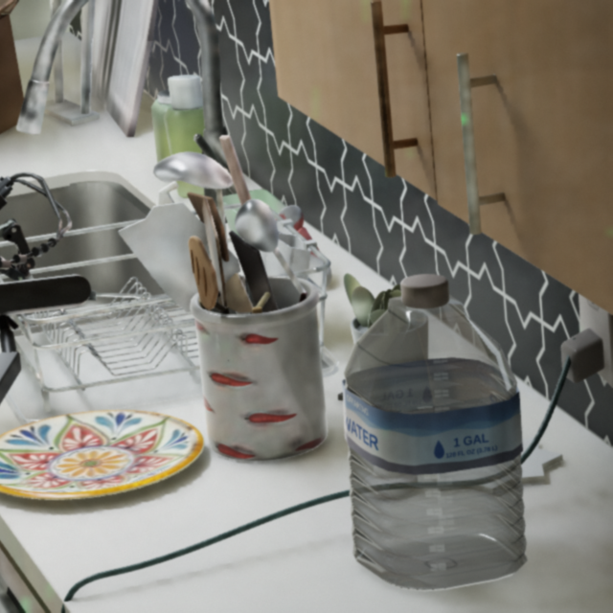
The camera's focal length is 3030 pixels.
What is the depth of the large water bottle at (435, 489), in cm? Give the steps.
Physical size ≈ 28.0 cm
Endpoints: (425, 308), (442, 589)
Size in pixels = √((442 − 425)² + (589 − 308)²) = 282 px
Distance from the camera = focal length × physical size / size in pixels = 3030 × 28.0 / 282 = 300.9 cm
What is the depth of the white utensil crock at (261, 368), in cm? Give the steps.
Physical size ≈ 13.5 cm
Endpoints: (201, 376), (320, 361)
Size in pixels = √((320 − 201)² + (376 − 361)²) = 120 px
Distance from the camera = focal length × physical size / size in pixels = 3030 × 13.5 / 120 = 340.9 cm
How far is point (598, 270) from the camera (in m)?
2.442
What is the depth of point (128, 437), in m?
3.473
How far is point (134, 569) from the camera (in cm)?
307.5
